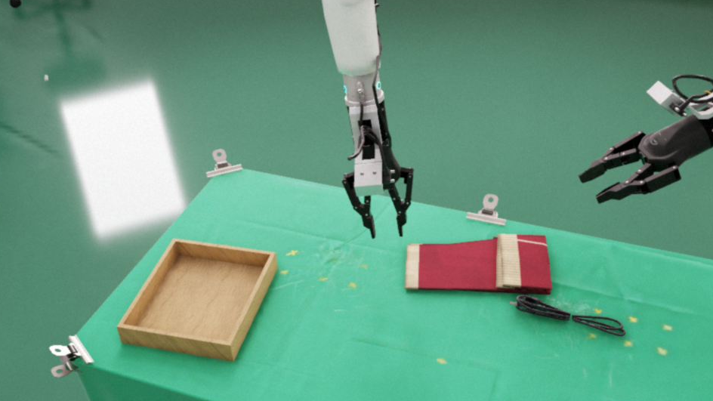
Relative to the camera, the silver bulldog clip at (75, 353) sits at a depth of 4.7 feet.
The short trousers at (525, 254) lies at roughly 5.2 feet from the camera.
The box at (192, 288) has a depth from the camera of 5.1 feet.
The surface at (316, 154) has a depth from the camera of 10.2 feet.
